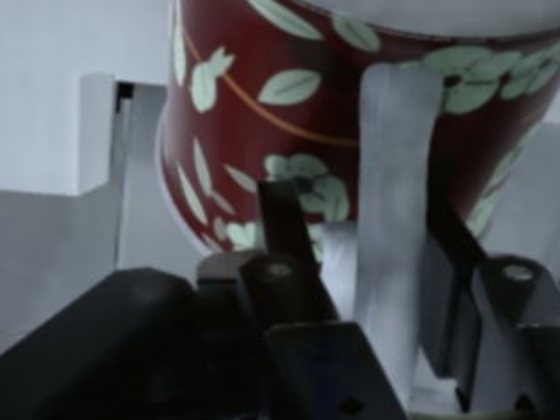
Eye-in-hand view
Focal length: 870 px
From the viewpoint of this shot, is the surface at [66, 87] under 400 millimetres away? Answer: Yes.
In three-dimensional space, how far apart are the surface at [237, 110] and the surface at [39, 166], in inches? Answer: I get 6.4 inches.
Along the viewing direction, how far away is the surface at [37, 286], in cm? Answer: About 123.7 centimetres from the camera.
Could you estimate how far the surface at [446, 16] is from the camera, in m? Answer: 0.131 metres.
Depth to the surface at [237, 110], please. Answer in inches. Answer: 6.5 inches.
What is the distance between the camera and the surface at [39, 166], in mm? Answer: The camera is 307 millimetres from the surface at [39, 166].
